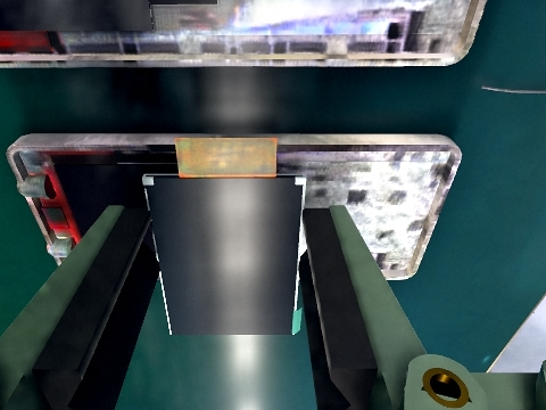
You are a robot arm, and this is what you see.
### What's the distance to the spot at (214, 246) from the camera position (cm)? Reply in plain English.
The spot at (214, 246) appears at a camera distance of 10.6cm.

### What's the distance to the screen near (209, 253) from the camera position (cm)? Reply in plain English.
The screen near (209, 253) appears at a camera distance of 10.8cm.

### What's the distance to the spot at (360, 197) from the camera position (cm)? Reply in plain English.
The spot at (360, 197) appears at a camera distance of 12.1cm.

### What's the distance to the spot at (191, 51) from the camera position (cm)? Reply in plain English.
The spot at (191, 51) appears at a camera distance of 9.1cm.

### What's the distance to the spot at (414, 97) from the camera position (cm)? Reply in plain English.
The spot at (414, 97) appears at a camera distance of 10.9cm.

